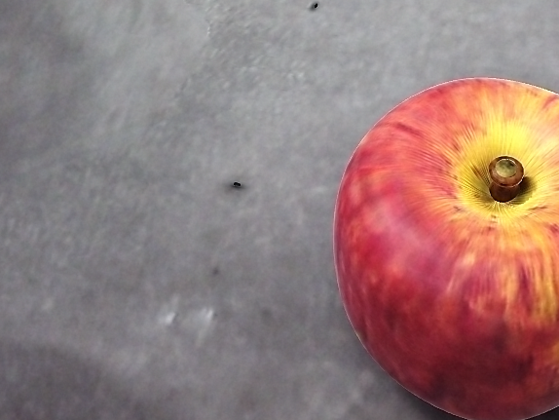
Is the spot at pixel 104,286 less than 500 millimetres from the camera? (yes/no)
Answer: Yes.
Could you work out the distance between the spot at pixel 408,350 and the spot at pixel 342,333? Tell me briefly.
Answer: About 52 millimetres.
Compared with the spot at pixel 342,333, is the spot at pixel 408,350 farther from the camera? (yes/no)
Answer: No.
From where this photo was taken, how far away is the red apple at 469,252? Tell me briefly.
Answer: It's 177 millimetres away.
